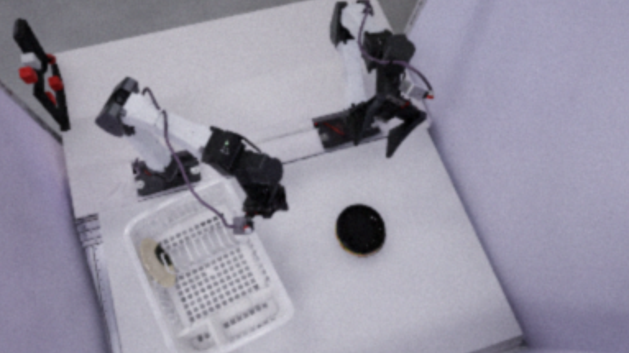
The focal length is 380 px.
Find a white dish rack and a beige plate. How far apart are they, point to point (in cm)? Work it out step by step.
White dish rack: pixel (191, 348), depth ≈ 101.8 cm
Beige plate: pixel (146, 245), depth ≈ 104.5 cm
Offset across the image ≈ 30.6 cm
Depth offset = 104.5 - 101.8 = 2.7 cm
Total distance = sqrt(offset across the image^2 + depth offset^2) = sqrt(30.6^2 + 2.7^2) = 30.7 cm
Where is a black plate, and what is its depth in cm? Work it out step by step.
Position in the image: (367, 229)
Edge pixels: (361, 203), (361, 254)
Size in pixels = 254 - 203 = 51 px
True size ≈ 15.4 cm
Depth = focal length * true size / size in pixels = 380 * 15.4 / 51 = 114.7 cm
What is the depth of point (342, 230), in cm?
112.3
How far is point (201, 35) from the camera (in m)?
1.349
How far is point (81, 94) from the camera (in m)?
1.264
